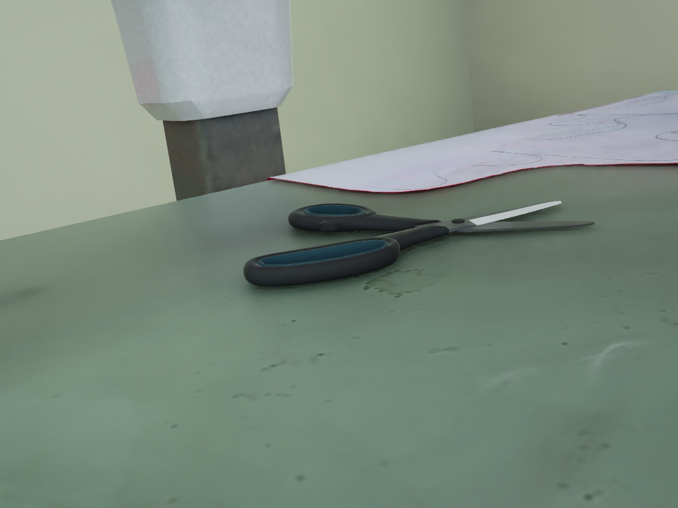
- The black handled scissors @ x=353, y=262 or the spot at x=423, y=157, which one's closer? Answer in a sentence.
- Of the two, the spot at x=423, y=157 and the black handled scissors @ x=353, y=262, the one nearest the camera is the black handled scissors @ x=353, y=262.
- Is the spot at x=386, y=263 or is the spot at x=613, y=110 the farther one from the camera? Answer in a sentence.
- For the spot at x=386, y=263 versus the spot at x=613, y=110, the deeper object is the spot at x=613, y=110.
- Tell me the distance between the black handled scissors @ x=353, y=262 and the spot at x=208, y=73. Answer in a sentence.
- Between the black handled scissors @ x=353, y=262 and the spot at x=208, y=73, the distance is 16.0 in.
- Distance of the spot at x=512, y=127 from the lens? Answer in a sentence.
- The spot at x=512, y=127 appears at a camera distance of 33.7 in.
